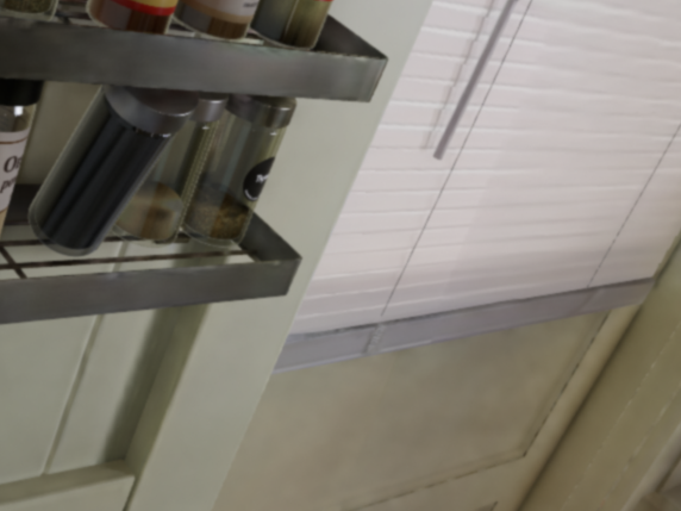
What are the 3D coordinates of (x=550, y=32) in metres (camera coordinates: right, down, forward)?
(0.185, -0.196, 0.963)

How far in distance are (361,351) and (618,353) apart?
24.13 inches

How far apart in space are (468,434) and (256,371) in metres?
0.704

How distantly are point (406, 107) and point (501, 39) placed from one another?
106mm

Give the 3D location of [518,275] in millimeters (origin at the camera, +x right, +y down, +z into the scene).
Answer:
(195, 22, 1189)

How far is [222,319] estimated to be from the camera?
0.706 m

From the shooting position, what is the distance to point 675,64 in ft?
3.744

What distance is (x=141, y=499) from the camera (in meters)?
0.765

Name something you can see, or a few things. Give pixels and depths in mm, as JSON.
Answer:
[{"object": "glass jar", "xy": [69, 220], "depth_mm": 529}]

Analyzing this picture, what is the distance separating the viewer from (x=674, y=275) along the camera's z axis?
1472 millimetres

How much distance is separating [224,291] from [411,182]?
16.00 inches

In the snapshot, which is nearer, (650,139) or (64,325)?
(64,325)

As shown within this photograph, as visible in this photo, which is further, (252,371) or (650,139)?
(650,139)

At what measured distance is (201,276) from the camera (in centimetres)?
56.3

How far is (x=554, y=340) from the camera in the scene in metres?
1.414

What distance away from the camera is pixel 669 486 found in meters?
1.631

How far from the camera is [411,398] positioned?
4.114ft

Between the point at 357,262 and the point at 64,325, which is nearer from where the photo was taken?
the point at 64,325
